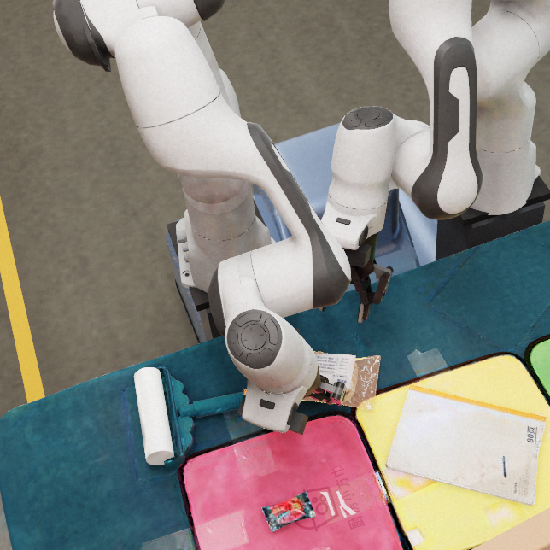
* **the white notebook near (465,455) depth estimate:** 1.55 m
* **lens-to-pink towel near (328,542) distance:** 1.49 m
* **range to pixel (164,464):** 1.58 m
